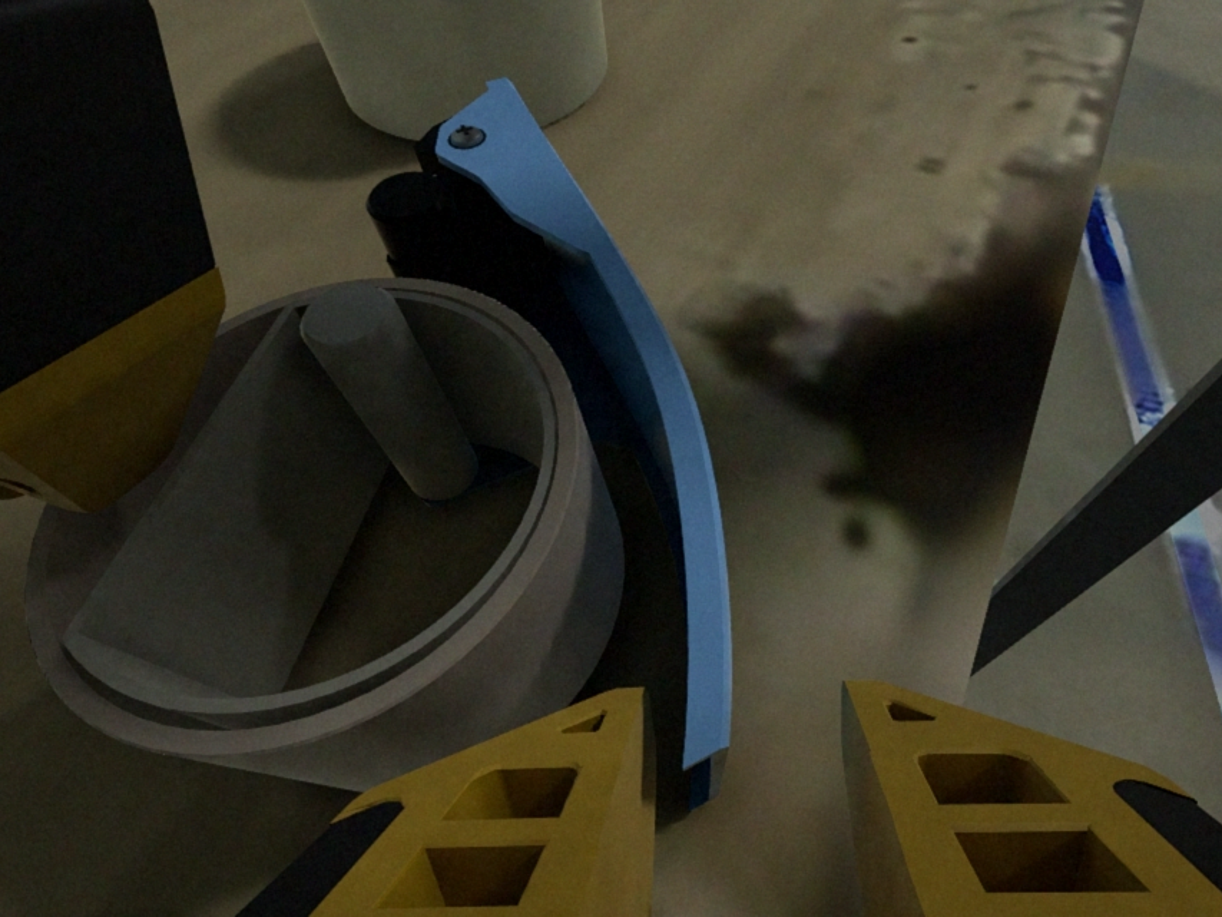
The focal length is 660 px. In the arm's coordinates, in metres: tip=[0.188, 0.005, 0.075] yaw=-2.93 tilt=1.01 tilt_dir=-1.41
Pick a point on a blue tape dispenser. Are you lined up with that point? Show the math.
Blue tape dispenser: pixel (251, 599)
Where the gripper would land if lowered vertically: (732, 756)
Offset right in the picture ≈ -0.085 m
Offset up in the picture ≈ 0.023 m
Picture right, in the arm's axes = (cos(yaw), sin(yaw)) = (cos(-2.93), sin(-2.93)) = (-0.978, -0.210)
Picture up, in the arm's axes = (-sin(yaw), cos(yaw)) = (0.210, -0.978)
Move = offset right · picture right + offset up · picture up = -0.085 · (-0.978, -0.210) + 0.023 · (0.210, -0.978) = (0.088, -0.005) m
Goal = tip + move = (0.188, 0.005) + (0.088, -0.005) = (0.276, 0.000) m
Distance to move = √(0.088² + (-0.005)²) = 0.088 m
Lined up (within 0.02 m)? 0.088 ≥ 0.02, so no
